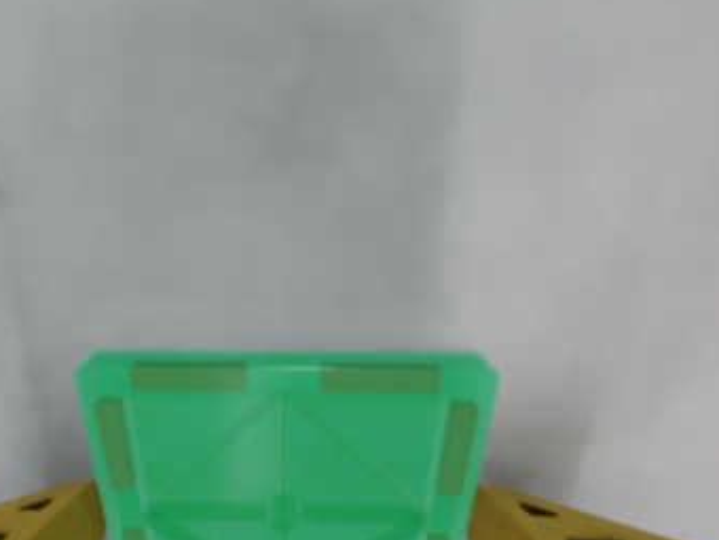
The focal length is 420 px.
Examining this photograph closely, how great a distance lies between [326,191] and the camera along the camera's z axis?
0.237ft

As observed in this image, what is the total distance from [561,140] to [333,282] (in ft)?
0.139

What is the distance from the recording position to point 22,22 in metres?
0.056

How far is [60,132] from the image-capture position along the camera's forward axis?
0.201 feet

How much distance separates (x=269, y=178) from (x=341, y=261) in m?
0.019

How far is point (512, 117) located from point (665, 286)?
1.68 inches

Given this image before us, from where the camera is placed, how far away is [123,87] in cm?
6.1

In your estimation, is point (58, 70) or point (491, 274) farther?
point (491, 274)

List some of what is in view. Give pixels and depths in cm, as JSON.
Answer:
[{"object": "green magnetic tile", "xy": [383, 477], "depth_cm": 8.1}]

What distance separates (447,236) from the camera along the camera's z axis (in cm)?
7.8

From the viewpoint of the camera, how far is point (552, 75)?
73 mm

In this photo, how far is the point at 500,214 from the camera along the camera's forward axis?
79 mm

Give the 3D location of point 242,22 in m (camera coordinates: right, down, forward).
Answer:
(-0.019, -0.036, 0.063)

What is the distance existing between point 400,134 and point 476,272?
28 mm

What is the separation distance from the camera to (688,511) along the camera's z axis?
108 mm

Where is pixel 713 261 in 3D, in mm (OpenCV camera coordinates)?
(58, -1, 88)
